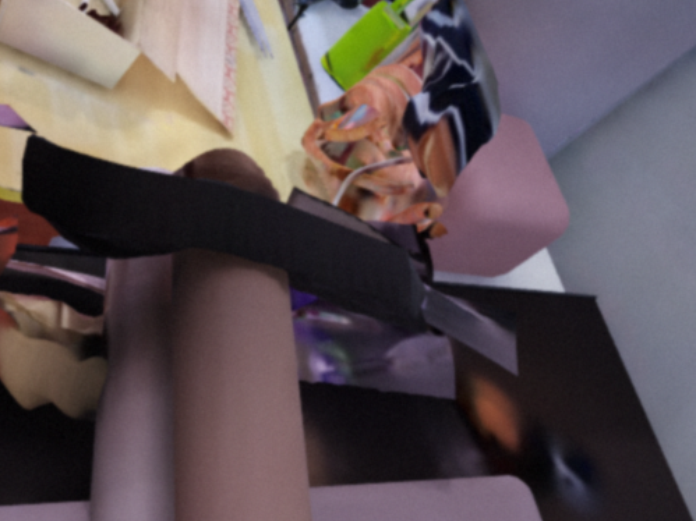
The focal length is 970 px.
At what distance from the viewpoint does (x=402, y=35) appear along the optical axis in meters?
0.980

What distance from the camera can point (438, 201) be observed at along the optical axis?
0.896 metres

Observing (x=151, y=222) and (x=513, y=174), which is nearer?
(x=151, y=222)

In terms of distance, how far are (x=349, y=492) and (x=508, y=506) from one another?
155 mm

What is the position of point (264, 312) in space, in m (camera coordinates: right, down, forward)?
(-0.049, 0.030, 0.575)

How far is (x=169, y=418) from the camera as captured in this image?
0.577 metres

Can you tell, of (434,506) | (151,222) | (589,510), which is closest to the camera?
(151,222)

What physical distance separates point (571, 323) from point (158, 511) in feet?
2.122

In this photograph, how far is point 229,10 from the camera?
3.231ft

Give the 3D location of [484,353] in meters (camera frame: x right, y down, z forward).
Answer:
(0.097, 0.065, 0.704)

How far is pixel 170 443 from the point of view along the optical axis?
57.0 cm

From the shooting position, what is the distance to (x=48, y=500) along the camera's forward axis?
24.15 inches

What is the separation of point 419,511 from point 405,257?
0.202 meters

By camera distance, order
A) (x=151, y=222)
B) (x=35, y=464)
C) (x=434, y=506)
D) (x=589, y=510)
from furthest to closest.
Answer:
(x=589, y=510) > (x=434, y=506) > (x=35, y=464) > (x=151, y=222)

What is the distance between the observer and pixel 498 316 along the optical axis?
82.3cm

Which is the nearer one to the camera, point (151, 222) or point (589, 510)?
point (151, 222)

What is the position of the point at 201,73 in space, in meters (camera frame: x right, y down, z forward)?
(-0.138, -0.177, 0.898)

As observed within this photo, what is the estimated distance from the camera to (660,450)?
1.065m

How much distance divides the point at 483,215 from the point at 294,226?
0.359 metres

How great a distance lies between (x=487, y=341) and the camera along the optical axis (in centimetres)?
72.7

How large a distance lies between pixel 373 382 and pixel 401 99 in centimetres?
26.0

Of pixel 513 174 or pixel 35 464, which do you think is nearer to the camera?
pixel 35 464

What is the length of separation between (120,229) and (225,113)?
37.8 centimetres
